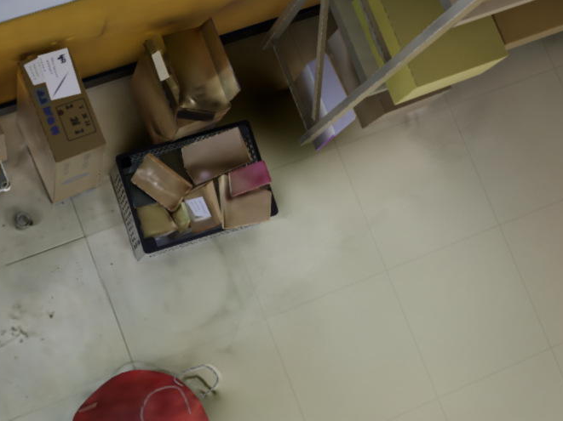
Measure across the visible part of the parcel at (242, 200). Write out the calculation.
Actual size ≈ 17.0 cm
Edges: (220, 202), (270, 198)
Size in the image = sqrt((270 - 220)^2 + (202 - 198)^2) = 50 px
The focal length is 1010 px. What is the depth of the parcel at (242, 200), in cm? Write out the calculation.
Distance from the camera = focal length * actual size / size in the image = 1010 * 17.0 / 50 = 343.4 cm
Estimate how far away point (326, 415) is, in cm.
364.5
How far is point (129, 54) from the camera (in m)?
3.531
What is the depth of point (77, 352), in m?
3.516
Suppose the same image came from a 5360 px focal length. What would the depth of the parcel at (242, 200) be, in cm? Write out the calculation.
Distance from the camera = focal length * actual size / size in the image = 5360 * 17.0 / 50 = 1822.4 cm
